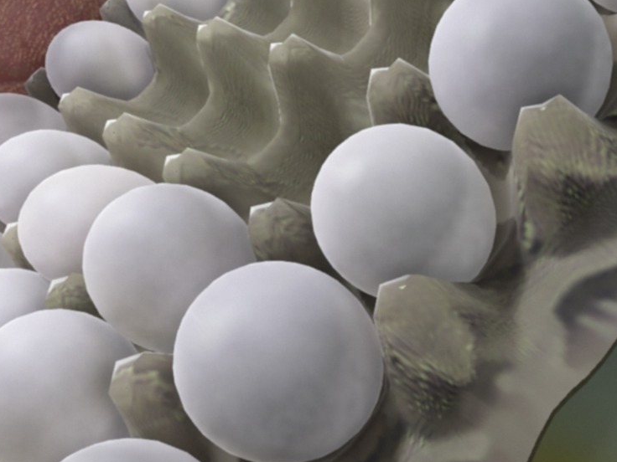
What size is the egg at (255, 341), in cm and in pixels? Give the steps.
True size: about 4.3 cm
Edge pixels: (204, 290), (351, 437)
Apparent size = sqrt((351 - 204)^2 + (437 - 290)^2) = 208 px
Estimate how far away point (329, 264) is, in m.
0.158
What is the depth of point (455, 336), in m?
0.125
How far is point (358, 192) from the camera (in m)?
0.128
